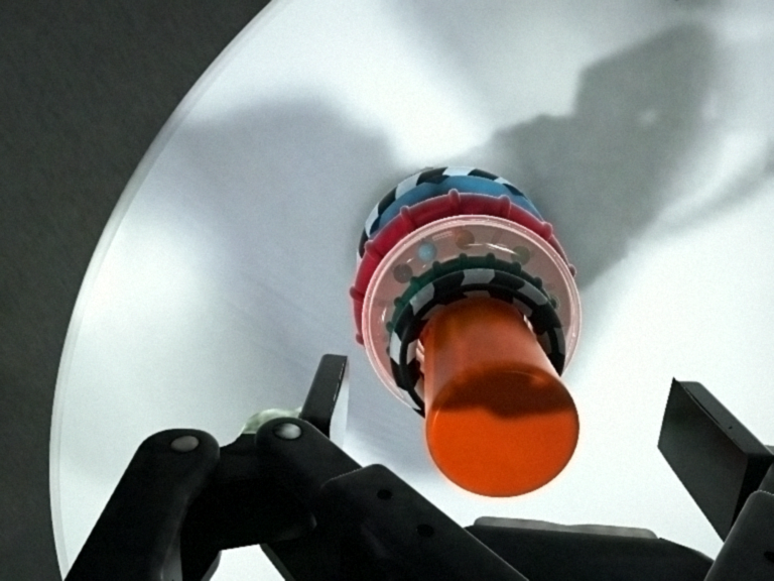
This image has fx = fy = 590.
left/right shift for the spot at pixel (640,160): 10 centimeters right.
fingertip-to-spot at pixel (770,366) distance: 27 centimeters.
the spot at pixel (218,417) separation from fingertips: 25 centimeters.
gripper-frame up/down to the spot at pixel (640,160): 4 centimeters up.
